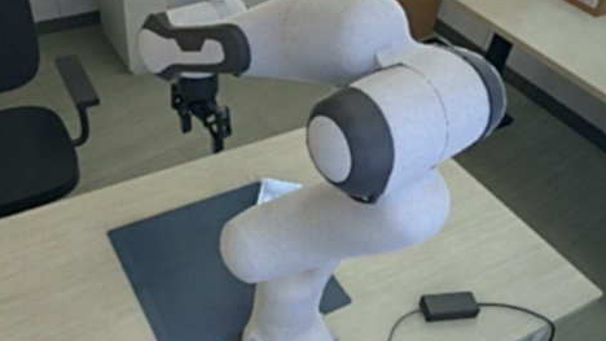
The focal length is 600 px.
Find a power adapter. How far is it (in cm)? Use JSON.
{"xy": [460, 305], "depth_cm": 119.5}
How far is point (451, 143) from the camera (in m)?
0.581
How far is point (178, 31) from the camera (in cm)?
78.5
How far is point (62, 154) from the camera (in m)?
1.894
